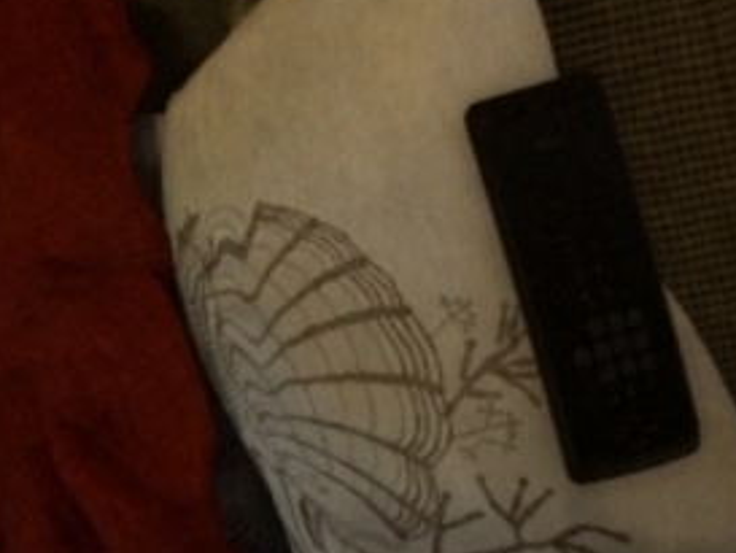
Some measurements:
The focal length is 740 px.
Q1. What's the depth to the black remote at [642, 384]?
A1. approx. 31 cm

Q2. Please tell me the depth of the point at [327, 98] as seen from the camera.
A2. approx. 32 cm

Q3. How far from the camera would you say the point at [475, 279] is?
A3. approx. 31 cm

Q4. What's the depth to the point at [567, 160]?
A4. approx. 29 cm

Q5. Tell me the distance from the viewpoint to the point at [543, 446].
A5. approx. 33 cm

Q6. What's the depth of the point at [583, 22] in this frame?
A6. approx. 34 cm

